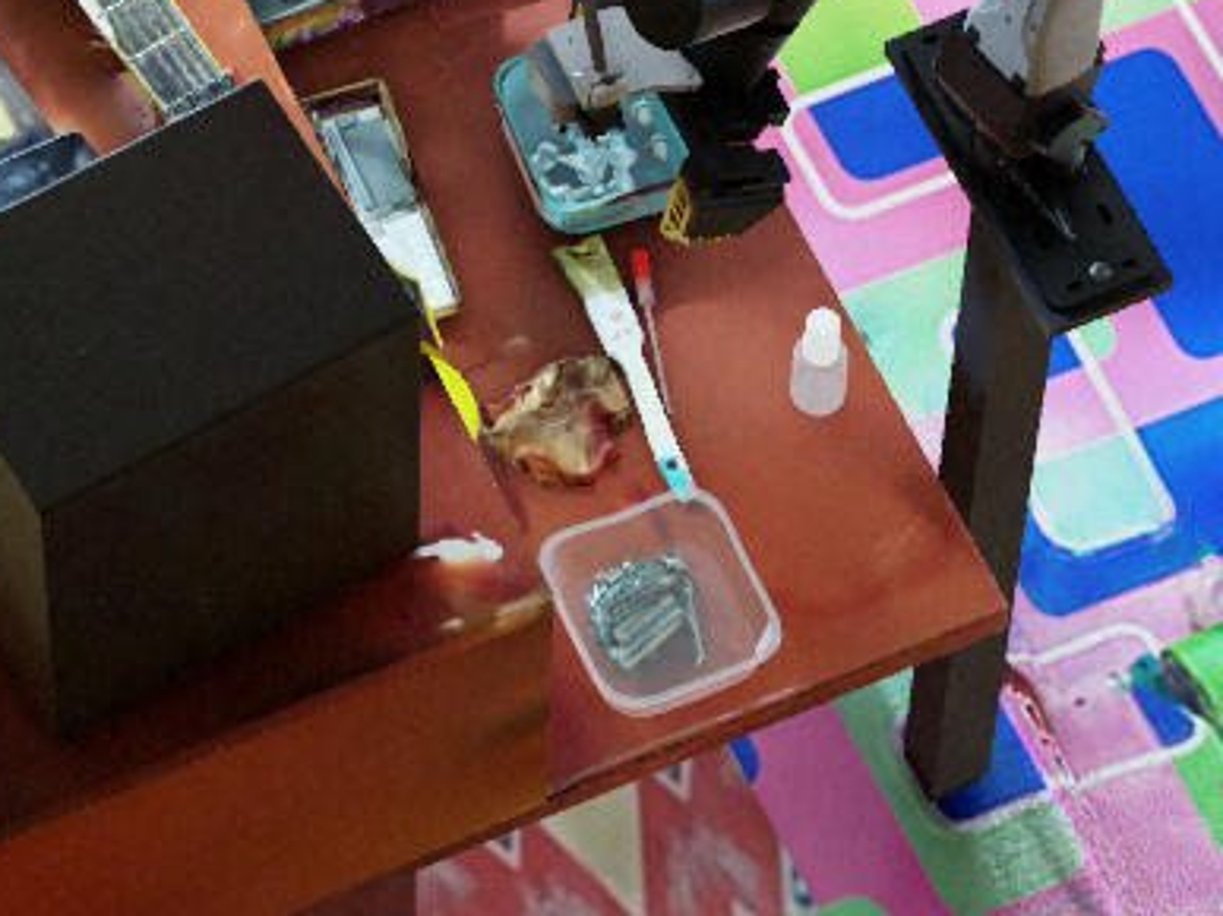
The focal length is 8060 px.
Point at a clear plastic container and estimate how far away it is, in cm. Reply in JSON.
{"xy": [731, 601], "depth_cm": 453.7}
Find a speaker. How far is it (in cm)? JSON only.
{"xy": [175, 443], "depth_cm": 401.1}
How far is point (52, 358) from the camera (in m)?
4.037
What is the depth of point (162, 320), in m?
4.046
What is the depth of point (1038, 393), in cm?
489.0
